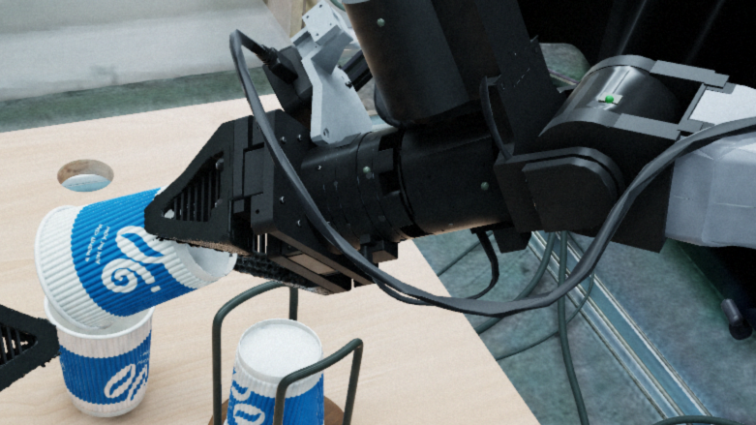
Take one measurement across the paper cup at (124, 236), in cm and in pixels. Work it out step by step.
Real size: about 6.4 cm
Opposite edges: (108, 199), (154, 305)
Size in pixels = sqrt((154 - 108)^2 + (305 - 199)^2) = 116 px
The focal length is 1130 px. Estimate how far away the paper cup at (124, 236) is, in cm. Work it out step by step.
Distance from the camera = focal length * real size / size in pixels = 1130 * 6.4 / 116 = 62.3 cm
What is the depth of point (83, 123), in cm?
109.1
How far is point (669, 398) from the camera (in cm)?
171.9
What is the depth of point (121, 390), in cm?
81.1
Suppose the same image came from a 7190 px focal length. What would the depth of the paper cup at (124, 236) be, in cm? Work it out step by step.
Distance from the camera = focal length * real size / size in pixels = 7190 * 6.4 / 116 = 396.7 cm
